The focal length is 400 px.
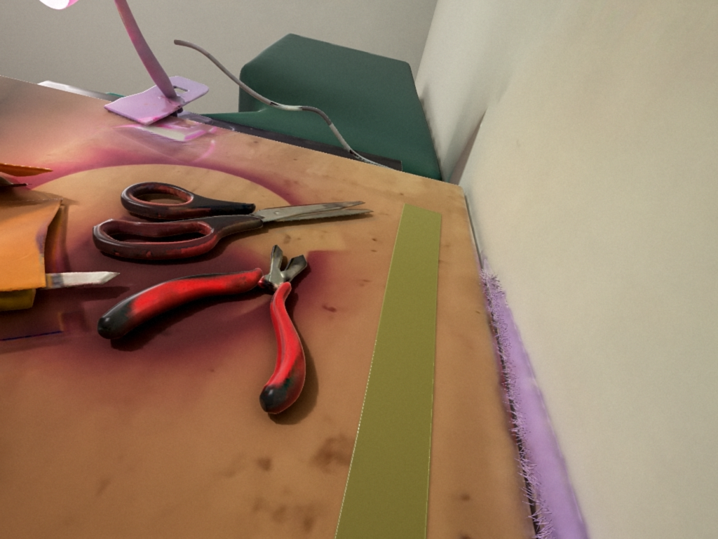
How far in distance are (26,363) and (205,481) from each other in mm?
100

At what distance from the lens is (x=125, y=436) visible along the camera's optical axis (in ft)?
0.54

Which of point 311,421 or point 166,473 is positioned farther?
point 311,421

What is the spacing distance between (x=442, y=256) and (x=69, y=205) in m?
0.27

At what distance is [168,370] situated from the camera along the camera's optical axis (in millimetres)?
193

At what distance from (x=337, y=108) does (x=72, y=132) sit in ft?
1.43

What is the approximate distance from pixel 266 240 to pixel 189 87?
279 millimetres

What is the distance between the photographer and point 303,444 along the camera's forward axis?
0.585 ft

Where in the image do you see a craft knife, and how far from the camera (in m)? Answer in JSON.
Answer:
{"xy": [93, 277], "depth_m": 0.217}

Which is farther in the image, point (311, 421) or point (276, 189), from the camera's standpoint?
point (276, 189)

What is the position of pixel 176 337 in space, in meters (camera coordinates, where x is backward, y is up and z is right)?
(-0.209, -0.035, -0.095)

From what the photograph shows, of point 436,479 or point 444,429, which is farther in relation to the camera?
point 444,429

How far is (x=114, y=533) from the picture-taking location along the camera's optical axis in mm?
139

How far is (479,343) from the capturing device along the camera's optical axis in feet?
0.83

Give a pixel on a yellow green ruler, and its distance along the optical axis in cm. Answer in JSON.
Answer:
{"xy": [392, 416], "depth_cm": 19.7}

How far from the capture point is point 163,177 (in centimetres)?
33.0

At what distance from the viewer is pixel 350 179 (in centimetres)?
40.3

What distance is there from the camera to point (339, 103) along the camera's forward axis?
72.4cm

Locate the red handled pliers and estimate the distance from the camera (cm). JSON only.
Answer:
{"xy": [291, 384], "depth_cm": 18.4}

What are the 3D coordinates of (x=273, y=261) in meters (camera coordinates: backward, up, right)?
(-0.263, 0.005, -0.056)
